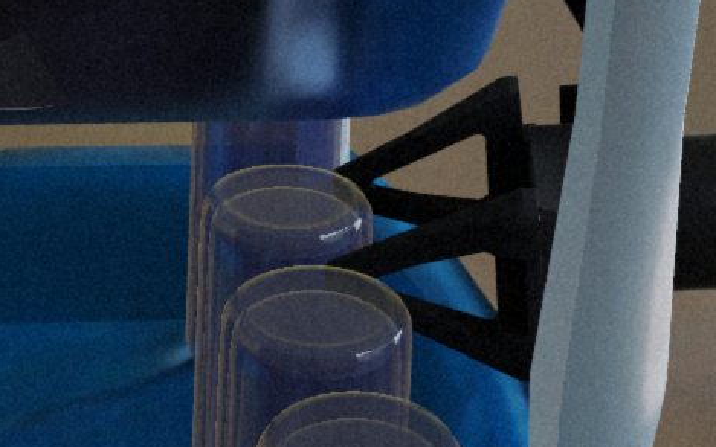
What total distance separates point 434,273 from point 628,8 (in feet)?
1.201

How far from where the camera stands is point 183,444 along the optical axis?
0.717m

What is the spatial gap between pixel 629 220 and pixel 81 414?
406mm

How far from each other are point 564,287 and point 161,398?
383 mm

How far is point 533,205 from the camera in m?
0.567

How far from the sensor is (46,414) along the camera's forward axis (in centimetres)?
73.1

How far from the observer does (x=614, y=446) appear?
404 millimetres

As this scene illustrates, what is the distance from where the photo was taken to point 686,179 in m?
0.599

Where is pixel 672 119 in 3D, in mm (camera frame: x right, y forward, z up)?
(67, 368, 22)

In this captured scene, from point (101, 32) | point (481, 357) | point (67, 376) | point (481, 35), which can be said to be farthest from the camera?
point (67, 376)

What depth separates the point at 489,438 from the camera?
616mm

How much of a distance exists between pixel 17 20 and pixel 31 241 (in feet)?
1.440

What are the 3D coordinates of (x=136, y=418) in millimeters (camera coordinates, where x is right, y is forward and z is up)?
(-94, 731, -83)

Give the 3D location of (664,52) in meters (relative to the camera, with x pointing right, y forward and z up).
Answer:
(0.064, 0.359, 0.036)

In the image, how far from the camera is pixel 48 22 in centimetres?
36.0

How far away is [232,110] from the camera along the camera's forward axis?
0.384 meters

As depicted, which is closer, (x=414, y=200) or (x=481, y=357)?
(x=481, y=357)

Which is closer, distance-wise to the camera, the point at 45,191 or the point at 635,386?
the point at 635,386

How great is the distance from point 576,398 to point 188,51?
0.121m

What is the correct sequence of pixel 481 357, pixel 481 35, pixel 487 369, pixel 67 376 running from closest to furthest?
1. pixel 481 35
2. pixel 481 357
3. pixel 487 369
4. pixel 67 376

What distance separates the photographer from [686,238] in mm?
598

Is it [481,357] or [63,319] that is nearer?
[481,357]

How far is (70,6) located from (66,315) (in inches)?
17.85
